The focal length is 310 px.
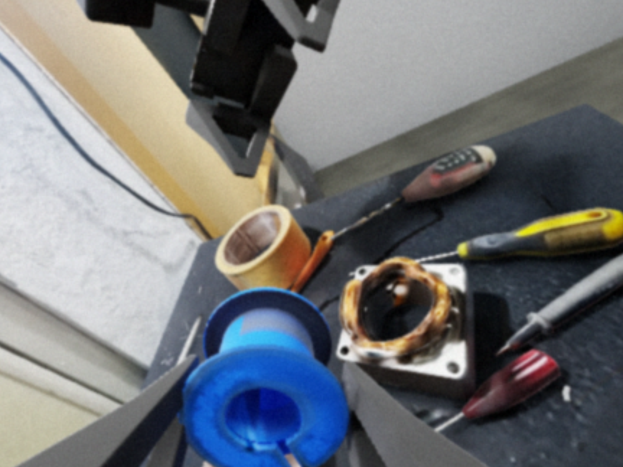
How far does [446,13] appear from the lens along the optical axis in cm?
144.2

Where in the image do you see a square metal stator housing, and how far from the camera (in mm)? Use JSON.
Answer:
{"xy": [367, 299], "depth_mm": 248}

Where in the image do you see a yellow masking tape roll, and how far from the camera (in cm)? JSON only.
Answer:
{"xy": [286, 245], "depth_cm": 32.5}

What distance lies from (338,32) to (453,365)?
1.62m

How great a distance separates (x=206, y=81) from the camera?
23.3cm

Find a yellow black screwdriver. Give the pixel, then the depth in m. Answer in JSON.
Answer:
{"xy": [553, 237], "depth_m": 0.236}

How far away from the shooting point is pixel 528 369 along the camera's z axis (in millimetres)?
196

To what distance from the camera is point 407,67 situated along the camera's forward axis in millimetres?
1584

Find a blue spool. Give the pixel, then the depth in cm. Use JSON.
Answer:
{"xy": [254, 385], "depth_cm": 8.6}

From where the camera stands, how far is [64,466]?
0.152 ft

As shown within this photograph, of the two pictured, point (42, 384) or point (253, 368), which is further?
point (42, 384)

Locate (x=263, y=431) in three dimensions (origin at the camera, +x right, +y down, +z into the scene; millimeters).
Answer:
(-17, 64, 99)

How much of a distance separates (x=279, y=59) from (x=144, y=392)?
0.22m

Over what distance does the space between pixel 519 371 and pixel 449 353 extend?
38 millimetres

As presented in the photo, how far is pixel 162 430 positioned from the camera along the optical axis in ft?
0.23

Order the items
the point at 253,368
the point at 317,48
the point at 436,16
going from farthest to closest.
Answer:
the point at 436,16 > the point at 317,48 > the point at 253,368

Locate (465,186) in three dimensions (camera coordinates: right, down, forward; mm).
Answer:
(145, -46, 327)

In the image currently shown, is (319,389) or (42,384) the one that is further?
(42,384)

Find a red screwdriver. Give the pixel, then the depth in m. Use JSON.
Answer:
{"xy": [534, 366], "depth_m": 0.196}

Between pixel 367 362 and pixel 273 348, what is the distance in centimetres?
14.9

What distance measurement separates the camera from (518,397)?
0.19 meters

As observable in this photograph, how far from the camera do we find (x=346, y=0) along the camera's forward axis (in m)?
1.38
